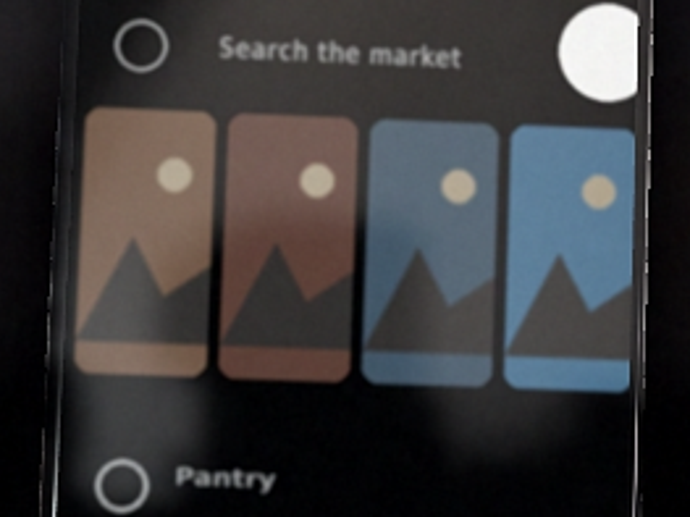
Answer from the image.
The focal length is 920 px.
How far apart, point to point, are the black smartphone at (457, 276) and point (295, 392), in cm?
Approximately 2.5 centimeters.
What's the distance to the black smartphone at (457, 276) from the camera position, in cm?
The camera is 11.4 centimeters from the black smartphone at (457, 276).
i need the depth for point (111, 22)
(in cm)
11.4 centimeters or so.
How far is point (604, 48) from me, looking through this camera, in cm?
Looks like 11.8 centimeters.
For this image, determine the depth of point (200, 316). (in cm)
About 11.2 centimeters.
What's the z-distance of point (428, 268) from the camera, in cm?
Roughly 11.4 centimeters.
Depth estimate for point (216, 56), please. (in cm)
Somewhere near 11.4 centimeters.
